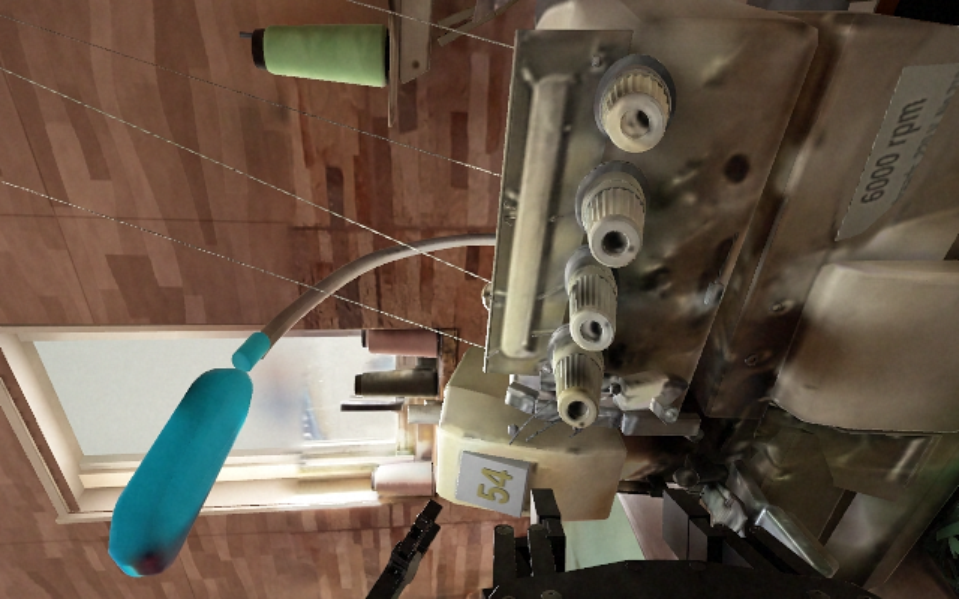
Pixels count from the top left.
On which side, left or right, of the fingers is pixel (944, 17)?
(A) left (B) right
B
Is pixel (823, 318) on the left or right of the gripper as seen in the photo?
(A) right (B) left
A
Can you tell me how I should move the hand, sideways, vertically and forward or back, to get to pixel (625, 390)?
(A) right by 1.8 cm, down by 3.4 cm, forward by 4.5 cm (B) right by 1.8 cm, up by 3.4 cm, forward by 4.5 cm
B
I want to know how far pixel (823, 318) is from the camera.
(A) 10.2 cm (B) 20.5 cm (C) 5.0 cm (D) 41.2 cm
B
vertical gripper-frame offset to pixel (823, 318)?
(A) up by 6.7 cm (B) down by 6.7 cm
A
